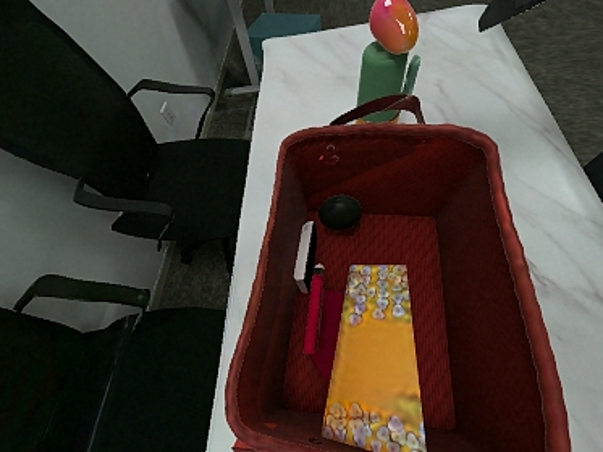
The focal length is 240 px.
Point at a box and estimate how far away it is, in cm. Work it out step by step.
Position in the image: (375, 318)
Endpoints: (331, 372), (416, 363)
Span in pixels = sqrt((416 - 331)^2 + (372 - 363)^2) = 85 px
Actual span: about 7.9 cm
Distance = focal length * actual span / span in pixels = 240 * 7.9 / 85 = 22.3 cm
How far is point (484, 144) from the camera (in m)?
0.29
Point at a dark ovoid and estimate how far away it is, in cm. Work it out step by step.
Position in the image: (337, 220)
Endpoints: (318, 213), (361, 213)
Span in pixels = 361 - 318 = 43 px
Actual span: about 7.0 cm
Distance = focal length * actual span / span in pixels = 240 * 7.0 / 43 = 39.1 cm
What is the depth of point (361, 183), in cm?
40.4
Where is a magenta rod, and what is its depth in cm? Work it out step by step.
Position in the image: (314, 320)
Endpoints: (308, 353), (319, 265)
Span in pixels = sqrt((319 - 308)^2 + (353 - 265)^2) = 89 px
Actual span: about 11.9 cm
Distance = focal length * actual span / span in pixels = 240 * 11.9 / 89 = 32.1 cm
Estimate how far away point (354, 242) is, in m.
0.44
